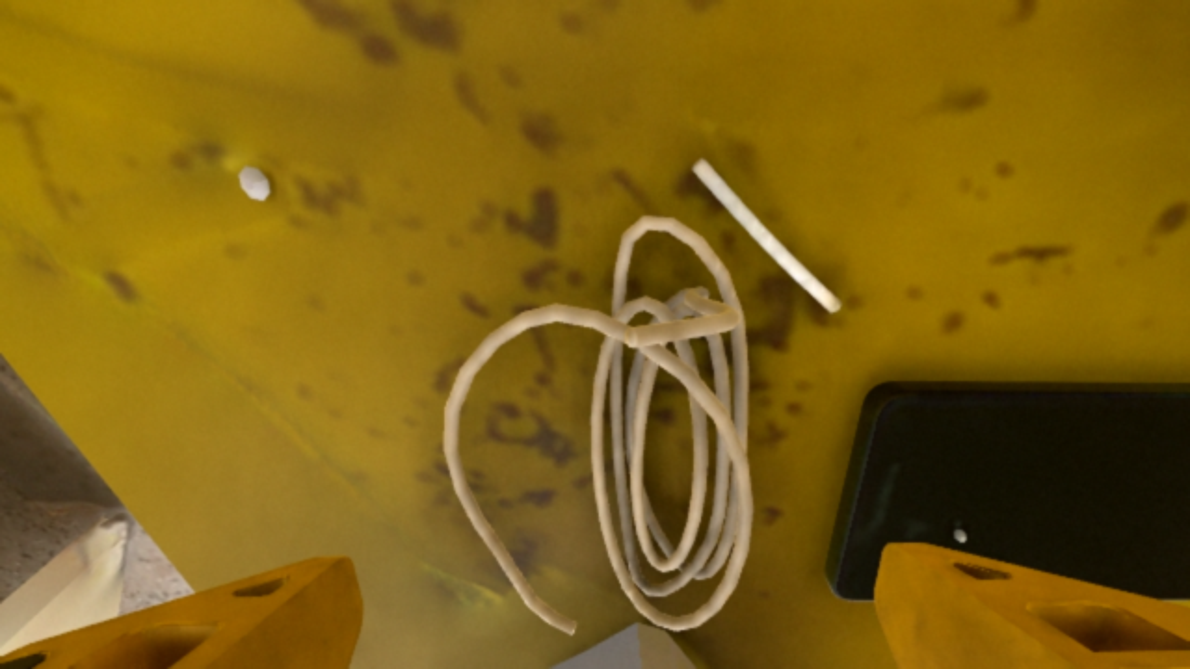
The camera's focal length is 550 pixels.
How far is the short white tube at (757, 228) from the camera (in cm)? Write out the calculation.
Actual span ≈ 4.8 cm
Endpoints: (695, 163), (836, 311)
Span in pixels = √((836 - 695)² + (311 - 163)²) = 204 px
Depth = focal length × actual span / span in pixels = 550 × 4.8 / 204 = 12.9 cm
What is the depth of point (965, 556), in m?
0.08
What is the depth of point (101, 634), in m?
0.07
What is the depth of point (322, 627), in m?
0.08
